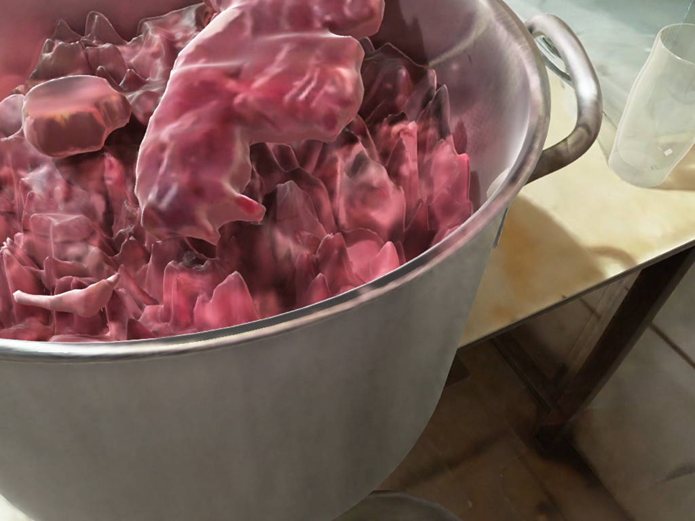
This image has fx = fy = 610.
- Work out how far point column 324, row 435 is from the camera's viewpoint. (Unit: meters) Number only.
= 0.248
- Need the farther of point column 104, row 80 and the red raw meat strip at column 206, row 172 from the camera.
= point column 104, row 80
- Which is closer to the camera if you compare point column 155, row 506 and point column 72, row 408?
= point column 72, row 408
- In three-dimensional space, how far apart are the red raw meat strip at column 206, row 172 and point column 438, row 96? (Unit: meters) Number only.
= 0.161
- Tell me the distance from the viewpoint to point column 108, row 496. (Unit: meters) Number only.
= 0.248
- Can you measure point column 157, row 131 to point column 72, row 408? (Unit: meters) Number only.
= 0.118
